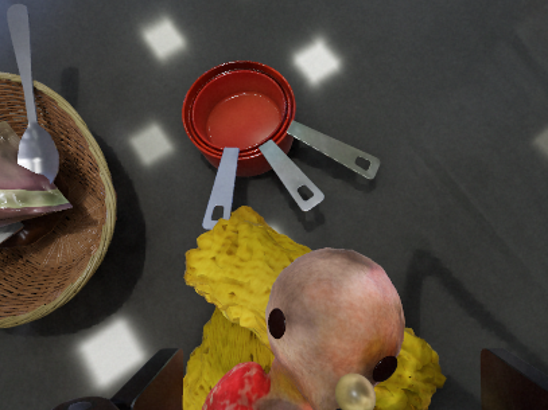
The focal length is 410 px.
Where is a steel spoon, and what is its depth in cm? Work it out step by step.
Position in the image: (43, 159)
Edges: (27, 8), (39, 173)
Size in pixels = √((39 - 27)² + (173 - 8)²) = 165 px
Real size ≈ 13.1 cm
Depth = focal length × real size / size in pixels = 410 × 13.1 / 165 = 32.6 cm
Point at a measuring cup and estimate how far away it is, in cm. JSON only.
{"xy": [274, 153], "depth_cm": 32.1}
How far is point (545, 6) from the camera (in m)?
0.42
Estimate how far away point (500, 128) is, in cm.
37.4
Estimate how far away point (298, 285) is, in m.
0.20
